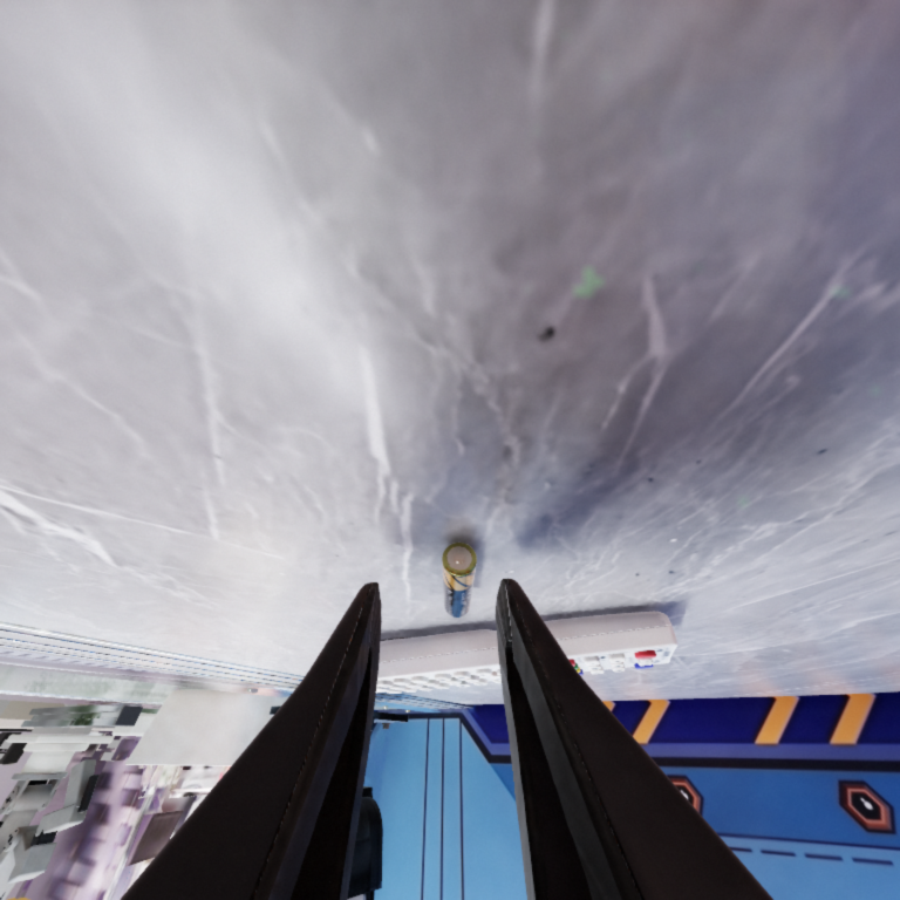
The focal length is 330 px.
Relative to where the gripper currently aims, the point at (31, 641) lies 278 mm to the left and 138 mm down.
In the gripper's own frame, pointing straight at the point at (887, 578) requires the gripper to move down.
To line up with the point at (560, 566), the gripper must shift right.
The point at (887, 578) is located 166 mm from the end effector's fingertips.
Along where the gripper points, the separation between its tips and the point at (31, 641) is 74 mm.
